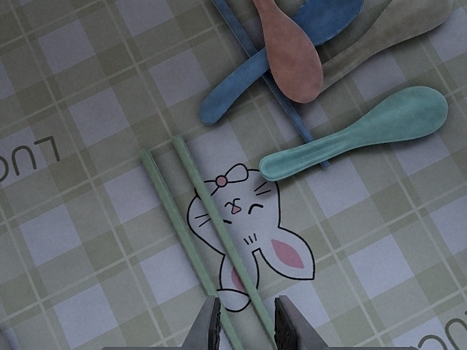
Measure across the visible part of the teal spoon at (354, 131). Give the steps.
True size ≈ 13.8 cm
Edge pixels: (259, 164), (446, 101)
Size in the image = √((446 − 259)² + (164 − 101)²) = 197 px
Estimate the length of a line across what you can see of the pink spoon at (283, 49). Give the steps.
True size ≈ 3.2 cm
Edge pixels: (267, 55), (311, 41)
Size in the image = √((311 − 267)² + (55 − 41)²) = 46 px
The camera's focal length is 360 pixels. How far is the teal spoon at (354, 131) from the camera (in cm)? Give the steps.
Depth = focal length × true size / size in the image = 360 × 13.8 / 197 = 25.2 cm
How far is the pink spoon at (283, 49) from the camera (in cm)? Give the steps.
Depth = focal length × true size / size in the image = 360 × 3.2 / 46 = 25.0 cm
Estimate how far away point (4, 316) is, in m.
0.248
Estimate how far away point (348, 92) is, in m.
0.264
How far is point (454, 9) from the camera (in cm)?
27.1
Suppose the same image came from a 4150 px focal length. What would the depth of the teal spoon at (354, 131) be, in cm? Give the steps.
Depth = focal length × true size / size in the image = 4150 × 13.8 / 197 = 290.7 cm
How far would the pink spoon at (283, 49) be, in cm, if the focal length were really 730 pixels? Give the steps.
Depth = focal length × true size / size in the image = 730 × 3.2 / 46 = 50.8 cm
